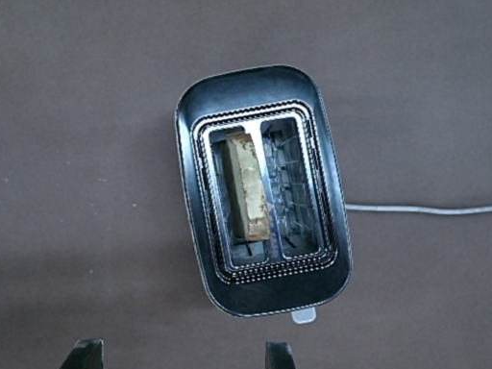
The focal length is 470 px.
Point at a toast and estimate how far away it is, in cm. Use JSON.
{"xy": [252, 215], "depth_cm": 42.9}
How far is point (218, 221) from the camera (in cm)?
46.7
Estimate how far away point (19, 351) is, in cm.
64.3
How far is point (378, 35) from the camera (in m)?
0.653
